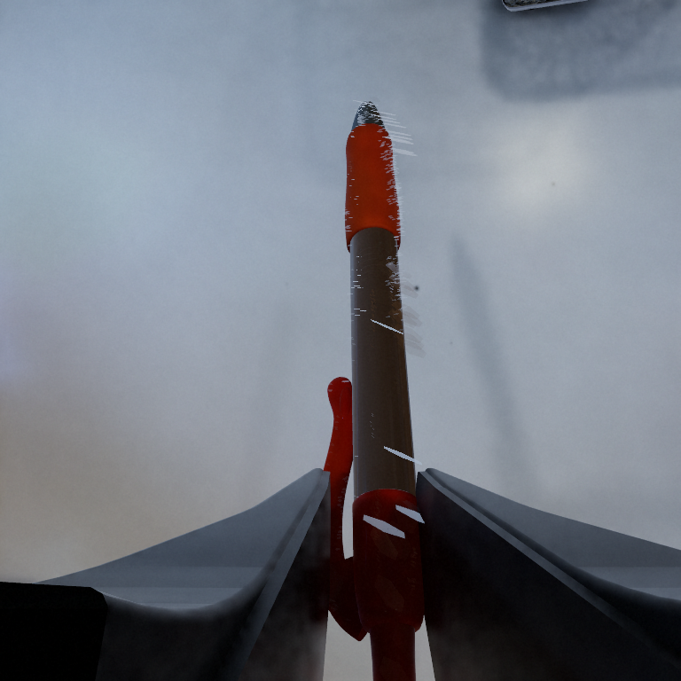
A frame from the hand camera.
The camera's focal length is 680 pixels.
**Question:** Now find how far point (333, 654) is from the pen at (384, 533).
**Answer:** Looks like 9.2 in.

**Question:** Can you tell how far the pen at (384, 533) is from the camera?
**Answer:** It's 3.9 in away.

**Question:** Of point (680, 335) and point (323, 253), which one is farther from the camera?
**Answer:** Point (323, 253) sits farther back.

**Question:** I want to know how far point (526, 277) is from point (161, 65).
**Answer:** Looks like 7.7 in.

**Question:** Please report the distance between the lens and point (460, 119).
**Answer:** Close to 10.9 in.

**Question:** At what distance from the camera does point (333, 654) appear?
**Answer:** Approximately 12.0 in.

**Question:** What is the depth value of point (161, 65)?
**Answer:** 12.6 in or so.

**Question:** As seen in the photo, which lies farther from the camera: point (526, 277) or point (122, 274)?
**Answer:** I'd go with point (122, 274).

